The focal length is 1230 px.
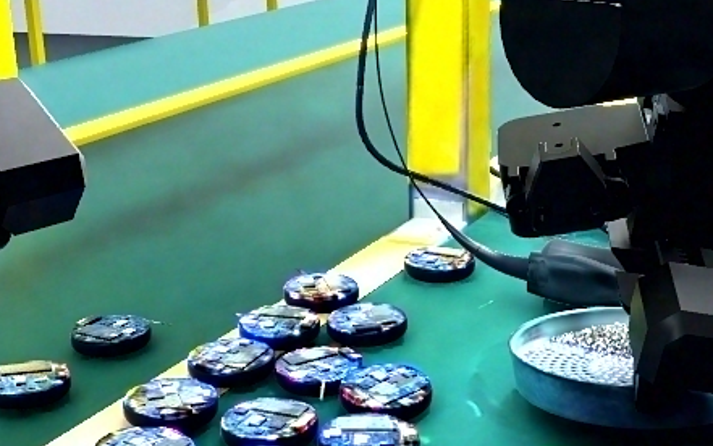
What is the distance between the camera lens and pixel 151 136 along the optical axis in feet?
4.120

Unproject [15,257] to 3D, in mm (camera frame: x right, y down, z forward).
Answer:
(-244, 25, 879)

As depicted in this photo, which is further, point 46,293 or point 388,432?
point 46,293

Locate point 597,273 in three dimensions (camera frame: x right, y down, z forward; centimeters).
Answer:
(13.6, 2.9, 69.1)

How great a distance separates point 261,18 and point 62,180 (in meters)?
1.704

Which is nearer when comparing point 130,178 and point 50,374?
point 50,374

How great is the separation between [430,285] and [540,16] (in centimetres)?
38.5

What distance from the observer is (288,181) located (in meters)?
1.056

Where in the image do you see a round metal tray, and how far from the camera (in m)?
[605, 401], 0.536 m

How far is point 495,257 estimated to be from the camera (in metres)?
0.728

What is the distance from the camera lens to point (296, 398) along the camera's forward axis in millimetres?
615

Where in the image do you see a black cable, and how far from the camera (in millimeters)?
[361, 83], 852 millimeters

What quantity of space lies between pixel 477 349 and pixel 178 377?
161 mm

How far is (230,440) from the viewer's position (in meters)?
0.558

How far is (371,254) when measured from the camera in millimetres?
830

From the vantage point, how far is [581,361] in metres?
0.602

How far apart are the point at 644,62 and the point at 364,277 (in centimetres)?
42.1

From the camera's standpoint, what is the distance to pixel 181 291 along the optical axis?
794mm

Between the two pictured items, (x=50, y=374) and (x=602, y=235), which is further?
(x=602, y=235)
